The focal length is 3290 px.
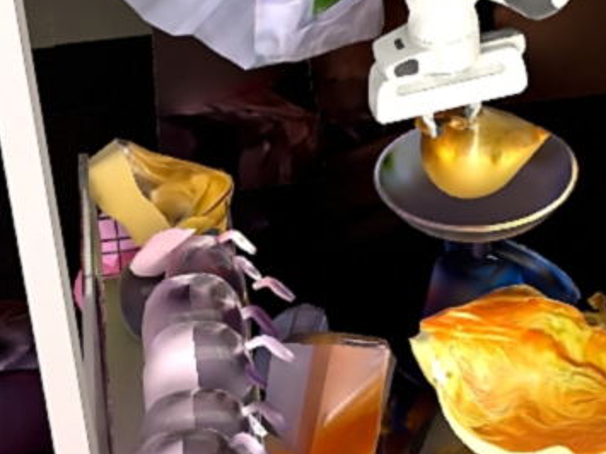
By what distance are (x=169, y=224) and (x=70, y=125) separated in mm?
1796

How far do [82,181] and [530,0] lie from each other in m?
0.630

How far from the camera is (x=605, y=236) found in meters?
5.422

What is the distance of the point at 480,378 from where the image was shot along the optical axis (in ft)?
13.729

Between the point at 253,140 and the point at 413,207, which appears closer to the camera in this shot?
the point at 413,207

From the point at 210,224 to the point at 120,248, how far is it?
0.195 meters

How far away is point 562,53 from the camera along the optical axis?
16.887 ft

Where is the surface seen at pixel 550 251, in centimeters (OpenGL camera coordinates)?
(40.9, -4.1, -543.4)

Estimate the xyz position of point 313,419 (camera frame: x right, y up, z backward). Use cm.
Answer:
(1.4, -25.5, -437.0)

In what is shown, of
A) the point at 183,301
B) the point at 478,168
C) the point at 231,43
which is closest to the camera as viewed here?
the point at 183,301

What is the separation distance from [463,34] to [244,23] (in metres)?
0.848

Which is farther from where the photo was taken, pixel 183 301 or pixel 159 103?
pixel 159 103

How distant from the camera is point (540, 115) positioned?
17.261 ft

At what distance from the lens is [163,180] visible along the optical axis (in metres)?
4.223

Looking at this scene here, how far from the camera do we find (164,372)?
3858mm

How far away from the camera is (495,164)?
423.4 centimetres

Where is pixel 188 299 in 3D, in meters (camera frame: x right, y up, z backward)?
(-0.136, -0.086, -3.915)

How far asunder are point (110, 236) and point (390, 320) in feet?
3.725

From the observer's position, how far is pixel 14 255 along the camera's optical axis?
5.650 m

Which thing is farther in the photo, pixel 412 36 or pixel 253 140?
pixel 253 140

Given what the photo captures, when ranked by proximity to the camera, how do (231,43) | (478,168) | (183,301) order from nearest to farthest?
(183,301) < (478,168) < (231,43)

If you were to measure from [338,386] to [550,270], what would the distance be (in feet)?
1.058

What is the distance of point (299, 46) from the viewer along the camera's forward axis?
488.8cm
